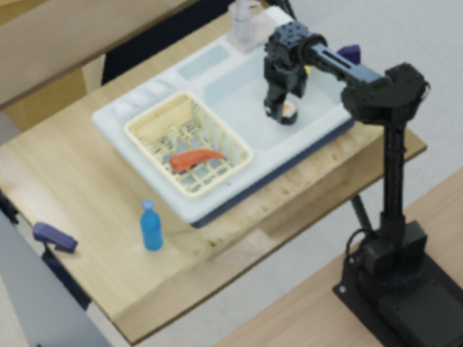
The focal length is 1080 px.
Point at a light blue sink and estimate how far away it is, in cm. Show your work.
Location: (219, 91)
Edges: (188, 56), (271, 181)
Span in the image = √((271 - 188)² + (181 - 56)²) = 150 px
Real span ≈ 25.5 cm
Distance = focal length × real span / span in the image = 1080 × 25.5 / 150 = 183.6 cm
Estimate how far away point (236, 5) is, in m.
1.73
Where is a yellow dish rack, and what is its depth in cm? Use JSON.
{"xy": [171, 109], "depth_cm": 173.2}
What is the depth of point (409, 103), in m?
1.40
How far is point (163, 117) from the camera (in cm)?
170.6
